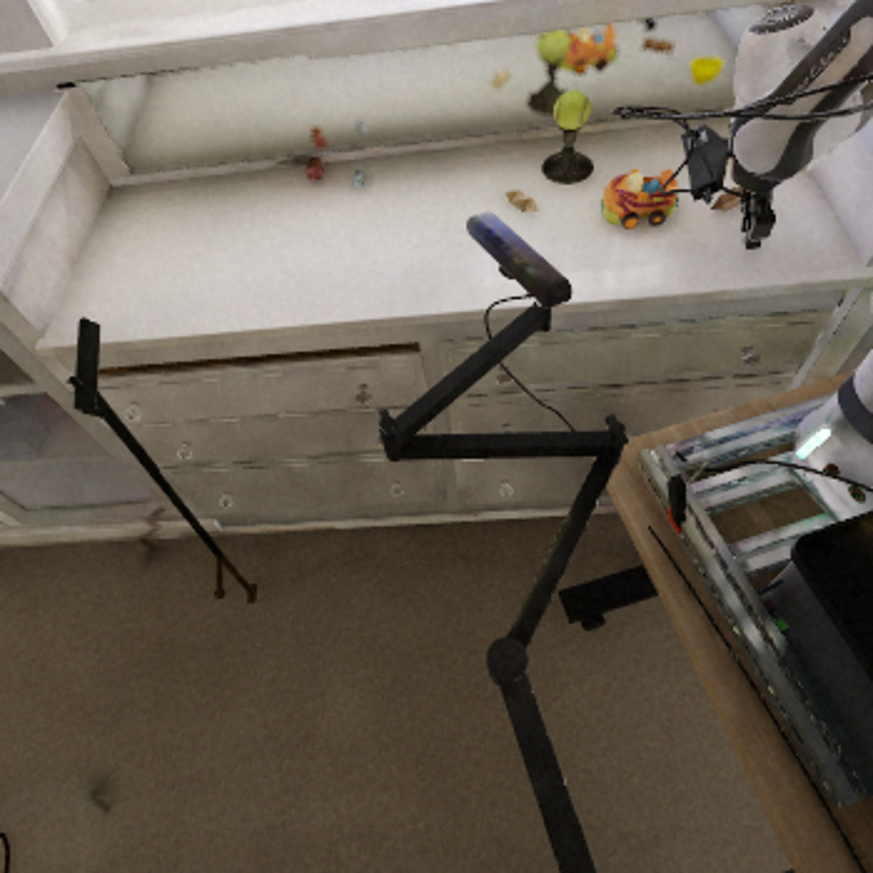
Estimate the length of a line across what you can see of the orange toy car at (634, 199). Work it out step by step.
Actual size ≈ 12.2 cm
Edge pixels: (601, 199), (677, 199)
Size in pixels = 677 − 601 = 76 px
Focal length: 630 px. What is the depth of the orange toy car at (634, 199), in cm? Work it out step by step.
Distance from the camera = focal length × actual size / size in pixels = 630 × 12.2 / 76 = 101.1 cm
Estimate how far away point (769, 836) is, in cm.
124.9
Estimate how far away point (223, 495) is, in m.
1.582
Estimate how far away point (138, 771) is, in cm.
144.8
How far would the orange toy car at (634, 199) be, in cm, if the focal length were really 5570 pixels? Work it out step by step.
Distance from the camera = focal length × actual size / size in pixels = 5570 × 12.2 / 76 = 894.1 cm
